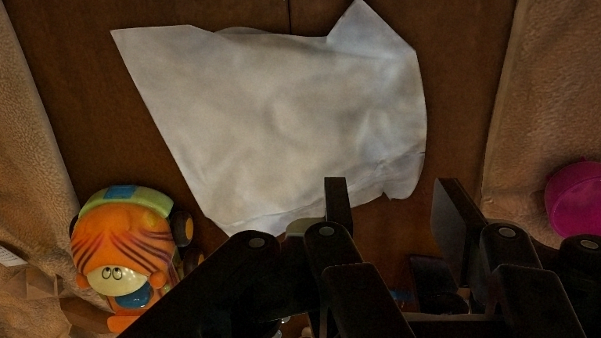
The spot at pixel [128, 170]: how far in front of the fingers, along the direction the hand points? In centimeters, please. approximately 19 cm
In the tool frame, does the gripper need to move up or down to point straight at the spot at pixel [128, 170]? down
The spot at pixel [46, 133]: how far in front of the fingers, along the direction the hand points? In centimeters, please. approximately 18 cm
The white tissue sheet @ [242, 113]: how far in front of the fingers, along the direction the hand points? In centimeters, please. approximately 17 cm
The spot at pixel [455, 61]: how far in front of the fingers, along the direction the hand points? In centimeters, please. approximately 17 cm
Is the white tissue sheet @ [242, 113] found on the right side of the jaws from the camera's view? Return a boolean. false
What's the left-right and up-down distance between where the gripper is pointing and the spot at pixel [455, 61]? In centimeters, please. right: 7 cm; up: 2 cm
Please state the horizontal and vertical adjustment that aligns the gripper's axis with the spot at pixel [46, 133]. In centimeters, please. left: 23 cm; down: 3 cm
